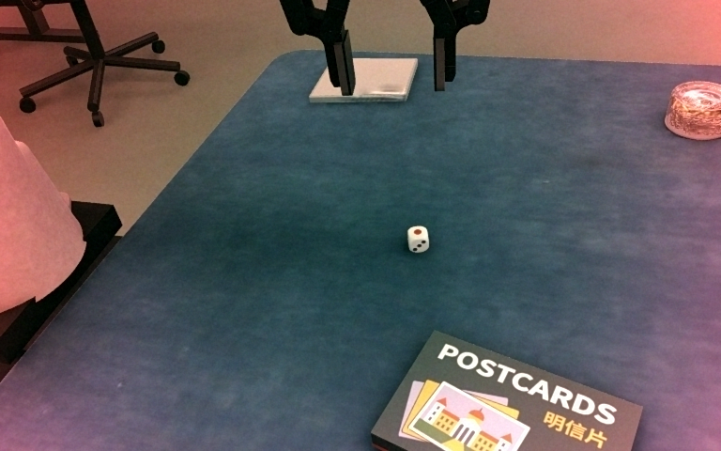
Input: Quick one: depth of the white die @ (419, 243)? [cm]
Output: 53.2
Input: Which is nearer in depth, the point at (550, 106) or the point at (423, 340)?
Output: point at (423, 340)
Input: How far is the point at (701, 383) from where the picture was taken? [cm]
Output: 41.7
